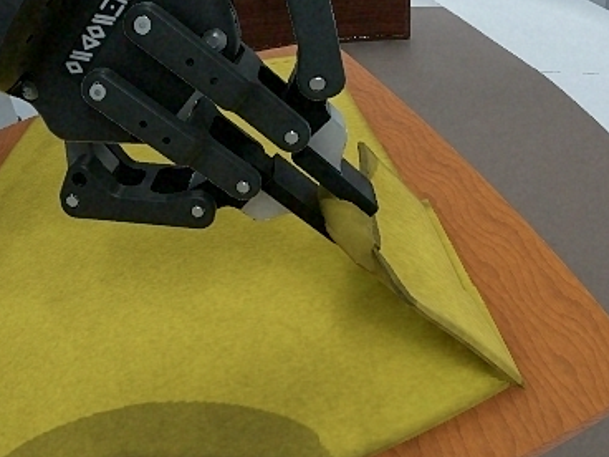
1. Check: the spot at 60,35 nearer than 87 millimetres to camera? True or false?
false
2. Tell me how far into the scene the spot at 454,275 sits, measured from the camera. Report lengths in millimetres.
200 millimetres
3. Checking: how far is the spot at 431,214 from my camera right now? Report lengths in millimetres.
243 millimetres
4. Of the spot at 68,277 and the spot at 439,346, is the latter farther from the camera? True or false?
false
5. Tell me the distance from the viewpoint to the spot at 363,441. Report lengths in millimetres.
152 millimetres
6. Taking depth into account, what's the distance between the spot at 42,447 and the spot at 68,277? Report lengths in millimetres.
103 millimetres
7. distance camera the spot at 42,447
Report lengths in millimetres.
157 millimetres
